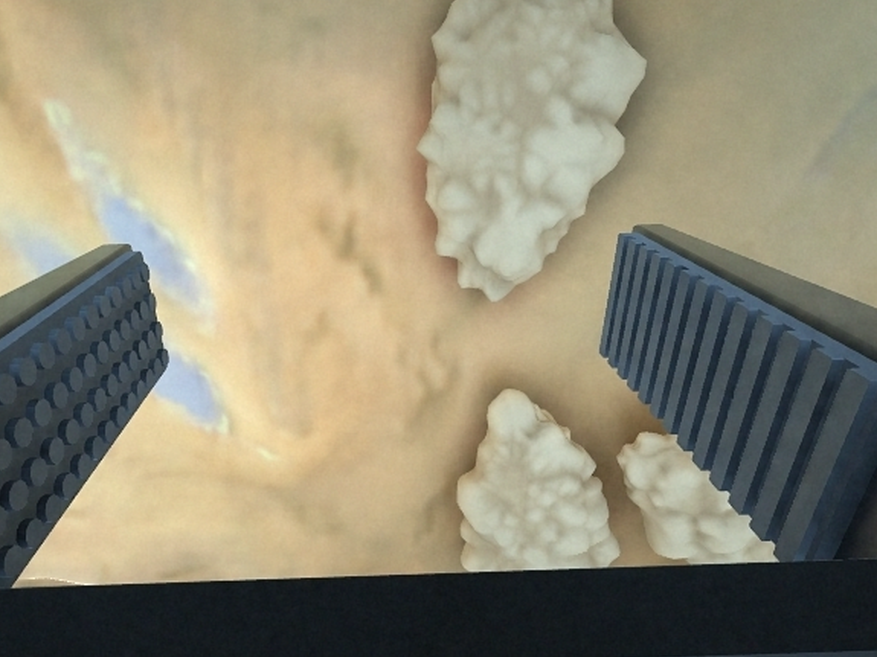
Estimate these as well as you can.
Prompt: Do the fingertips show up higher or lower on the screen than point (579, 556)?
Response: higher

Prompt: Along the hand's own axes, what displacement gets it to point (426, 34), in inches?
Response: 0.6 inches right, 1.9 inches up and 4.0 inches forward

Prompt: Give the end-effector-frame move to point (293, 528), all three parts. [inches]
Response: 1.4 inches left, 5.3 inches down and 3.2 inches forward

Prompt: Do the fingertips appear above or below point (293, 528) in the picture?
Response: above

